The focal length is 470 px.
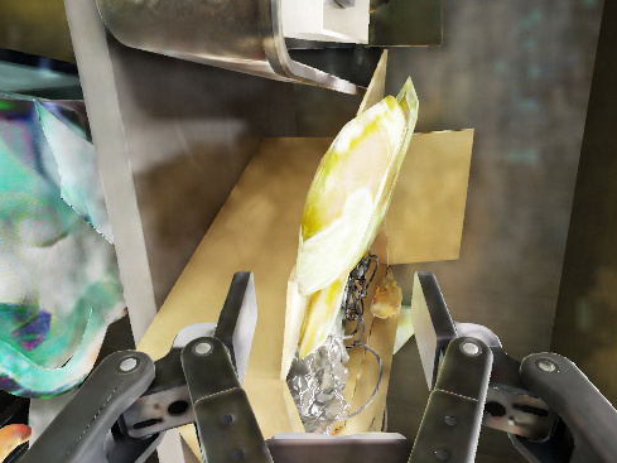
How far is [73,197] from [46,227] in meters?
0.06

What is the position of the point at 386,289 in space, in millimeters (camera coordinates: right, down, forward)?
(96, 70, 569)

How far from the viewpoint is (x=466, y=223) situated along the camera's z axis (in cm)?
62.9

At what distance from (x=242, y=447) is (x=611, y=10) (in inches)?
22.37

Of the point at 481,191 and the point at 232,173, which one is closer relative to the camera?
the point at 232,173

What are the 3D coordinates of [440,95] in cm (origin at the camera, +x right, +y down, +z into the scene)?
(16.8, -17.2, 58.0)

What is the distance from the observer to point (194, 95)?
387 mm

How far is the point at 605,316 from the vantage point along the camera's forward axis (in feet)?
1.46

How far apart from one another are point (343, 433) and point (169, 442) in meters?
0.16

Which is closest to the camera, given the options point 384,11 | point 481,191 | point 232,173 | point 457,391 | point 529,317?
point 457,391

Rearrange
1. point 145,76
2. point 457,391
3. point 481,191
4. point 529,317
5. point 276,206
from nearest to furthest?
point 457,391
point 145,76
point 276,206
point 481,191
point 529,317

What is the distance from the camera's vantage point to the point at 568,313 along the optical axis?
57.1cm

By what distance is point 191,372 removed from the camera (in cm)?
12.0

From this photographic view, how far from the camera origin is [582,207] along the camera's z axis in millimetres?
536

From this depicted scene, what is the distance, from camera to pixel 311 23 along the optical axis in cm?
24.2

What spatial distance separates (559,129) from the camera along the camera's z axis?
0.56 metres

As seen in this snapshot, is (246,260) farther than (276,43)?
Yes

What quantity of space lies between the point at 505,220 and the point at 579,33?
23.5 centimetres

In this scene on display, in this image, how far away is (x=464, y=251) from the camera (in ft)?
2.11

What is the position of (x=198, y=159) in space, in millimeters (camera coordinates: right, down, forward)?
(-92, -61, 400)

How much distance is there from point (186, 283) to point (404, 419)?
0.54m

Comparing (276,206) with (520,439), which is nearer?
(520,439)

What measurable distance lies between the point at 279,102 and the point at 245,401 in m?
0.51
